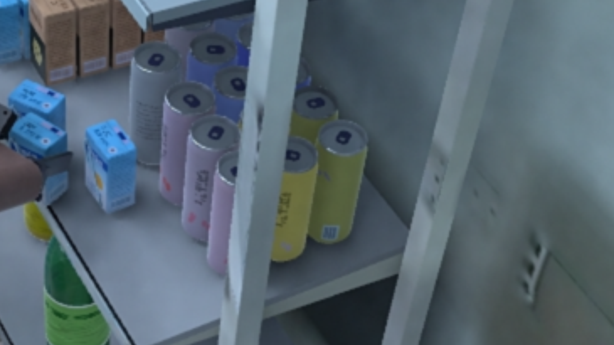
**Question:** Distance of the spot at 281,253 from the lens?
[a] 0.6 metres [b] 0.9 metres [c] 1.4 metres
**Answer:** [c]

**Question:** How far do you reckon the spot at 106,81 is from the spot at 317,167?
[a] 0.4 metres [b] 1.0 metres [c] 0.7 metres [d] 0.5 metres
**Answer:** [a]

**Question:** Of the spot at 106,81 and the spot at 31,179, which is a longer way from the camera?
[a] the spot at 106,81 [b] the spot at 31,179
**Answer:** [a]

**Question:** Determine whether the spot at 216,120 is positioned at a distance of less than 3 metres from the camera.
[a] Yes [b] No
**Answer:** [a]

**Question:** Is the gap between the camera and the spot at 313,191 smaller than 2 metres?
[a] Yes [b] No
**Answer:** [a]

